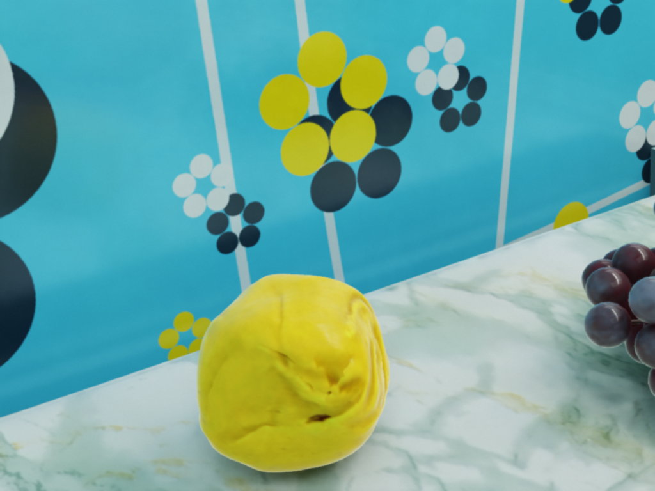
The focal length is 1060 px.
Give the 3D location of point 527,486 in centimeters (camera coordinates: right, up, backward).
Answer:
(7.3, -8.8, -38.8)

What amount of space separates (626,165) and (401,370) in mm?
284

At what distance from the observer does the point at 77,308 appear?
0.52 meters

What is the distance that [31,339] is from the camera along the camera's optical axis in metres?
0.52

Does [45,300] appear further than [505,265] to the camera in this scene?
No

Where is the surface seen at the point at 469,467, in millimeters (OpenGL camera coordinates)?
(53, -84, -401)

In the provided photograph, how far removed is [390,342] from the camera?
0.49 m

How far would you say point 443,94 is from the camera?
58.8 centimetres

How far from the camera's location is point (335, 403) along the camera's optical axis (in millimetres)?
372

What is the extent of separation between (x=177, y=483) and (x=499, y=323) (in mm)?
173

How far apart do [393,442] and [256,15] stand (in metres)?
0.22

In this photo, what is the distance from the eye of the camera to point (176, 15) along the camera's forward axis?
1.630 ft

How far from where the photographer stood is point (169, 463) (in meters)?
0.42

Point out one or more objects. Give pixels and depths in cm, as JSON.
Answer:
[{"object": "yellow fruit", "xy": [304, 360], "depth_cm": 36.7}]

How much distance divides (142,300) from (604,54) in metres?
0.31

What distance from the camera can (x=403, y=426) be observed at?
0.43 m

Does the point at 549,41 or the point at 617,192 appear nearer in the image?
the point at 549,41
